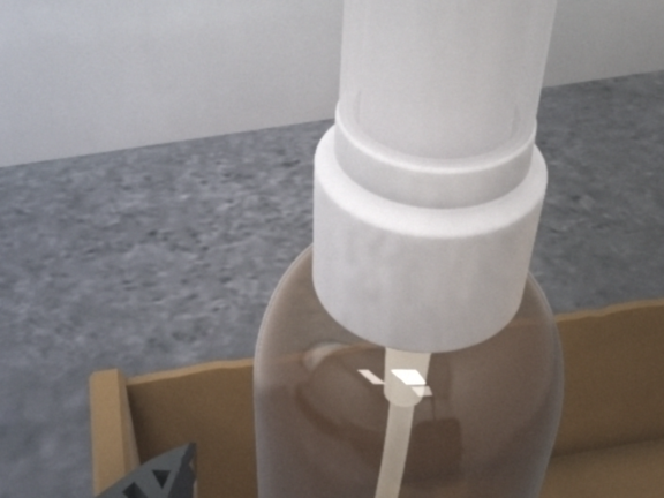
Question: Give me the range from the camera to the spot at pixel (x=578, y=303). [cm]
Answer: 23.9 centimetres.

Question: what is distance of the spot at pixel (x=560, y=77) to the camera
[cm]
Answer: 31.9 centimetres.

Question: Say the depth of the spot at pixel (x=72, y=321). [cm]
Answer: 23.1 centimetres.

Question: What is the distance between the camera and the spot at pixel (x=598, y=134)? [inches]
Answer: 11.7 inches.

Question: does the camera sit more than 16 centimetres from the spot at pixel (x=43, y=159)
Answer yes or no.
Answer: Yes.

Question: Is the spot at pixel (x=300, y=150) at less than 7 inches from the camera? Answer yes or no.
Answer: No.

